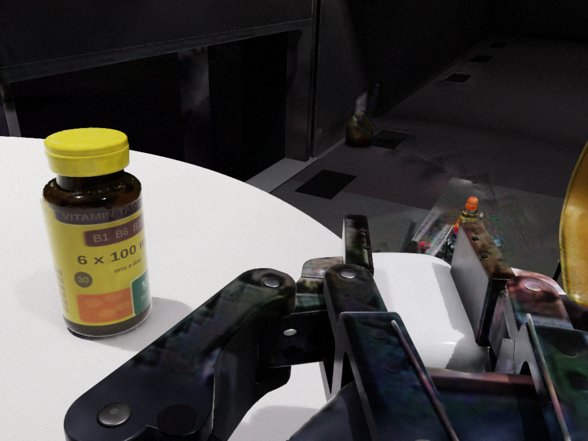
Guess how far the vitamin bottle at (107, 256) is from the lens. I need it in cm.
26.4 cm

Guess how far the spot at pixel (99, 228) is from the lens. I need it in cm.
25.7 cm

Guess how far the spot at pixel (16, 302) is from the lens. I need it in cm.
31.2 cm

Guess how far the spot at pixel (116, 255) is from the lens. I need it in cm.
26.7 cm

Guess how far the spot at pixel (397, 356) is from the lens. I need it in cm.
9.0 cm

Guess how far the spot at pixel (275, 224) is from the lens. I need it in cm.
42.9 cm

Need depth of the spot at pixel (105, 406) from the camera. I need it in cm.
8.1 cm

